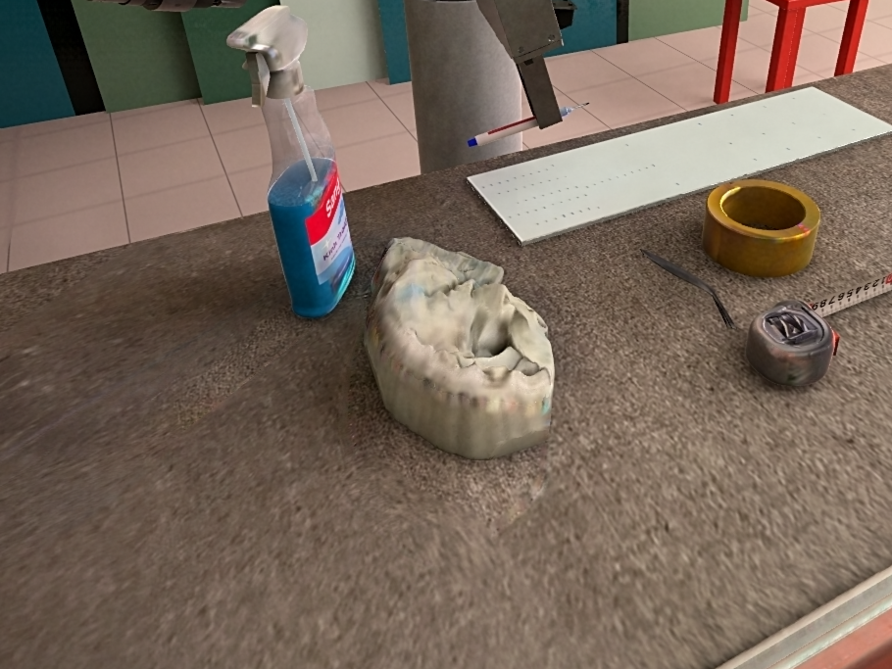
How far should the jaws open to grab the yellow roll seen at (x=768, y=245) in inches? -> 3.9
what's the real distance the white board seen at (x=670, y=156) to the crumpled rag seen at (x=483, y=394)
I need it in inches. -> 18.1
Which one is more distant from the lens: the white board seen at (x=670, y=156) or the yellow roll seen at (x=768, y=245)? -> white board
